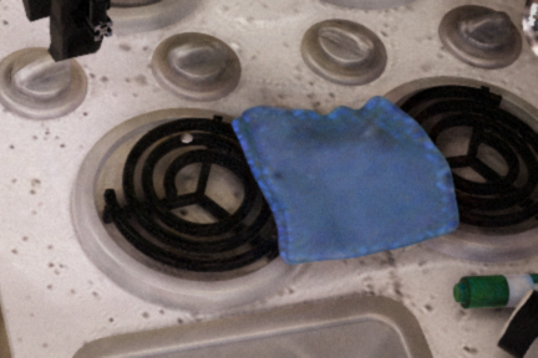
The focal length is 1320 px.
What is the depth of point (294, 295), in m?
0.696
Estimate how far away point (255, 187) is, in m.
0.716
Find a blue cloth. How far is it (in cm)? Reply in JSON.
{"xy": [350, 183], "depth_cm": 72.4}
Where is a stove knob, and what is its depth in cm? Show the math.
Pixel: (34, 71)
Edges: (11, 75), (71, 75)
Apparent size = 71 - 11 = 60 px
Actual size ~ 3.5 cm
Distance from the camera = focal length * actual size / apparent size = 1320 * 3.5 / 60 = 77.0 cm
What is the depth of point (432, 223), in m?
0.714
